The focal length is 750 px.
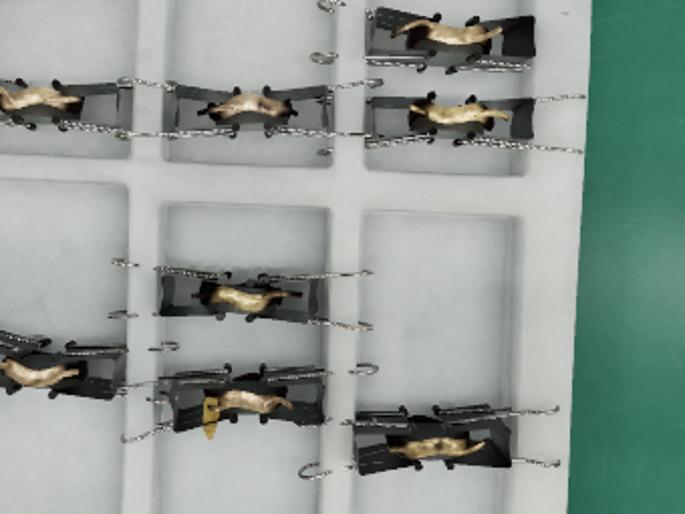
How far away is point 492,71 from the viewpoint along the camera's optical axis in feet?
1.341

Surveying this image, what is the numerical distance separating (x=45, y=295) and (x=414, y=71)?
0.233m

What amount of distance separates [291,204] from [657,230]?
21.6 cm

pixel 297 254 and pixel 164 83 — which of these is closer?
pixel 164 83

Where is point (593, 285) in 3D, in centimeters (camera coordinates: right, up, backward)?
(14.2, -1.6, -44.4)

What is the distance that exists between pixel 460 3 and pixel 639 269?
18.3cm

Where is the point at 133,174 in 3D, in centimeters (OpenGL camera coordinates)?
(-10.6, 4.2, -36.9)

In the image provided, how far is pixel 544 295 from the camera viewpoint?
0.394 metres

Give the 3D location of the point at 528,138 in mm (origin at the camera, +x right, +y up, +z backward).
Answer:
(91, 59, -377)

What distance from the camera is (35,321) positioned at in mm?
393

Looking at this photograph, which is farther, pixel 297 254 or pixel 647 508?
pixel 647 508

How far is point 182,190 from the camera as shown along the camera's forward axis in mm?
372

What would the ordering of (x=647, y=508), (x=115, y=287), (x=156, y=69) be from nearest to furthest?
(x=156, y=69), (x=115, y=287), (x=647, y=508)

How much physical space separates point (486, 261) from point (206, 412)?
170mm

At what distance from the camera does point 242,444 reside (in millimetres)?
409

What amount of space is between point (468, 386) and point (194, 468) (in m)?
0.156

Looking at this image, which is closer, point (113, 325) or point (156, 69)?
point (156, 69)

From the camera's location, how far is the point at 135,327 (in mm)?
374

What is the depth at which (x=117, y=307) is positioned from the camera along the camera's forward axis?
1.304 feet

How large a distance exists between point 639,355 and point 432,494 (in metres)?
0.145

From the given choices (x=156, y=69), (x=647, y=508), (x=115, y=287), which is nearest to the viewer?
(x=156, y=69)

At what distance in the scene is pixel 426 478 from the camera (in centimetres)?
42.0

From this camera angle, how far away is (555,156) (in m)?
0.389
